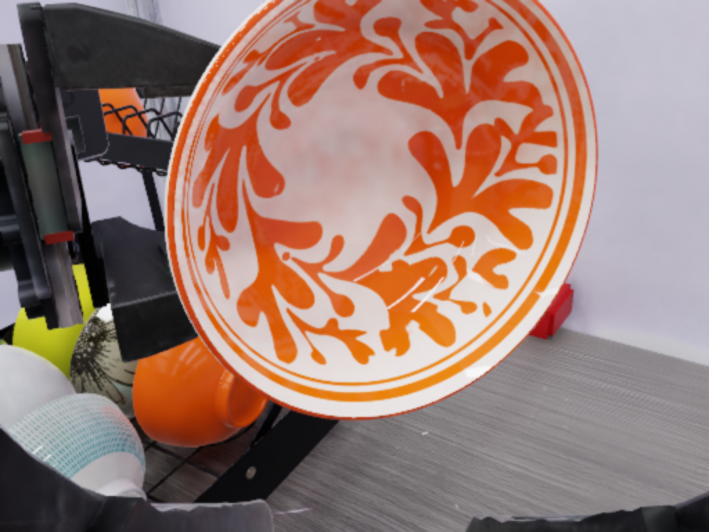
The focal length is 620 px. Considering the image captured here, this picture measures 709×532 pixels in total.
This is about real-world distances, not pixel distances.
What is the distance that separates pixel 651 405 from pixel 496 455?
0.147 metres

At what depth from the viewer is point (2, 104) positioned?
160mm

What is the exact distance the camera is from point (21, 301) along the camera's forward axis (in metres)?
0.178

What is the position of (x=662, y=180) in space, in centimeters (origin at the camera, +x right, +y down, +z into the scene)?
(27.5, -7.6, 55.4)

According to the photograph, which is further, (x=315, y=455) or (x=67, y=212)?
(x=315, y=455)

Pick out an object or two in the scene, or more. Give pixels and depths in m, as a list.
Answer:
- orange patterned white bowl [472, 136]: 0.189 m

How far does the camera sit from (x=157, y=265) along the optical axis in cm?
20.9

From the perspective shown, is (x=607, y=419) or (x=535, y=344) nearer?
(x=607, y=419)

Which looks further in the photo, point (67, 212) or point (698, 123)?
point (698, 123)

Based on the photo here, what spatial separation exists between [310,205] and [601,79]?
454mm

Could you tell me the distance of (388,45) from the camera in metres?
0.169

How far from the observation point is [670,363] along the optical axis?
22.07 inches

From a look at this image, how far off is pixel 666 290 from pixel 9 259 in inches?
22.30

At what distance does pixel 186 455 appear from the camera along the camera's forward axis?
0.484 meters

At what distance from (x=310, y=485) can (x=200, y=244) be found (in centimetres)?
34.4

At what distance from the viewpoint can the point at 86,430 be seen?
0.354 meters

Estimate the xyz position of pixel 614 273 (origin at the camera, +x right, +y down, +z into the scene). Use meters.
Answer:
(0.256, 0.008, 0.612)

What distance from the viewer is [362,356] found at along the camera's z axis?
0.595ft
